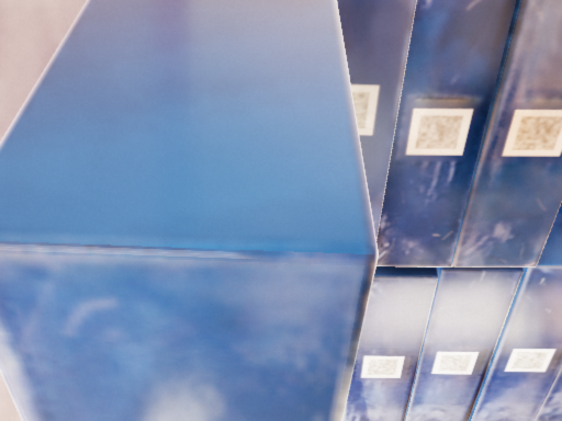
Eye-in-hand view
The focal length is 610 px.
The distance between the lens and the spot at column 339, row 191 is 4 cm.
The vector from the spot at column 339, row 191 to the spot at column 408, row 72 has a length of 11 cm.
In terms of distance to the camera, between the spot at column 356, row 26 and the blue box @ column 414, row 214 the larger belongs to the blue box @ column 414, row 214.
